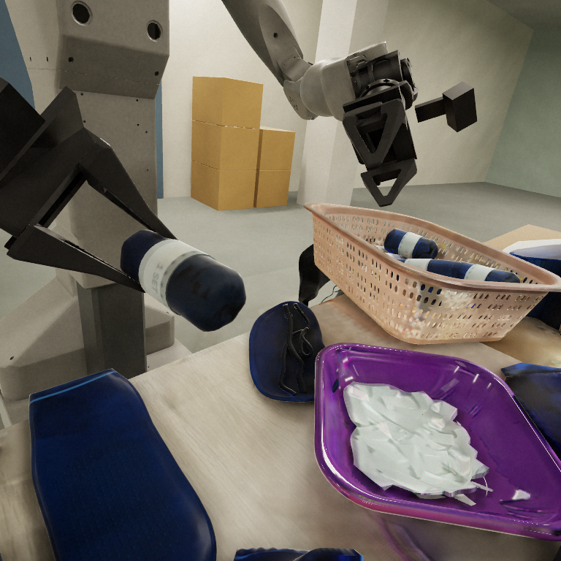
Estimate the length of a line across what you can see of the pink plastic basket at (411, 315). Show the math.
True span ≈ 32.5 cm
Edge pixels: (313, 239), (518, 322)
Span in the image = sqrt((518 - 313)^2 + (322 - 239)^2) = 221 px
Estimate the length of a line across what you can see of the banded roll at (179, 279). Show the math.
True span ≈ 3.9 cm
Edge pixels: (163, 305), (199, 249)
Span in the image = sqrt((199 - 163)^2 + (305 - 249)^2) = 67 px
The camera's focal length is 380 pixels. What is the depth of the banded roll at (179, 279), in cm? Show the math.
Distance = focal length * true span / span in the image = 380 * 3.9 / 67 = 22.1 cm
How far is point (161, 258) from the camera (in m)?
0.228
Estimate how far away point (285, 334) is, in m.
0.462
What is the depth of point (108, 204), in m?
0.778
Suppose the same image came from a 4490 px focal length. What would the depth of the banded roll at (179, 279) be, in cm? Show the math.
Distance = focal length * true span / span in the image = 4490 * 3.9 / 67 = 261.4 cm
